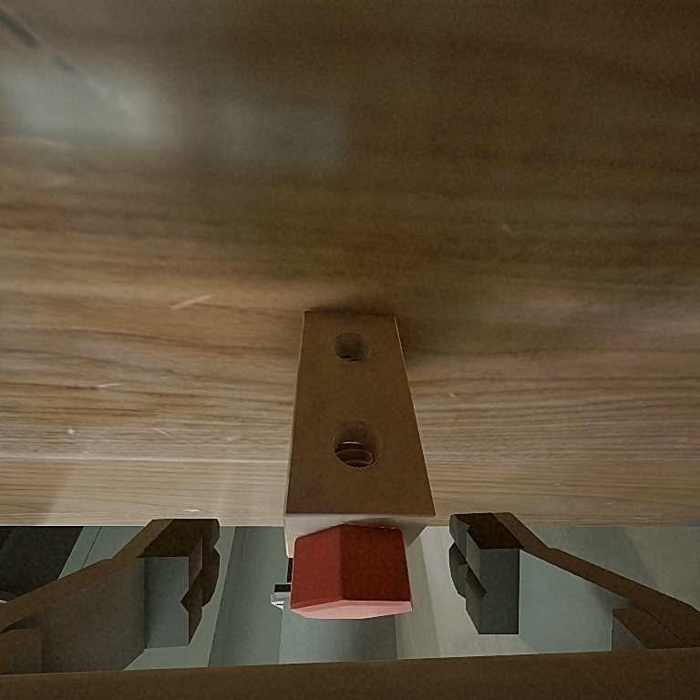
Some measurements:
Which is closer to your fingertips, the surface at (355, 637) or the surface at (676, 273)?
Answer: The surface at (676, 273).
How much more forward travel do the fingers need to be level with the surface at (201, 465)?
Answer: 9.7cm.
Lateral offset, tool tip to the surface at (201, 465)?
Answer: 7.2cm to the left.
